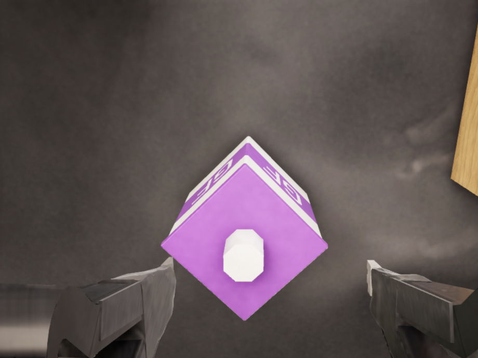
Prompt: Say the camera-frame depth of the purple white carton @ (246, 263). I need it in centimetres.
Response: Roughly 19.8 centimetres.

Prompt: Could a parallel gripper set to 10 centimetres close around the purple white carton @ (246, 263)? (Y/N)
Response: Y.

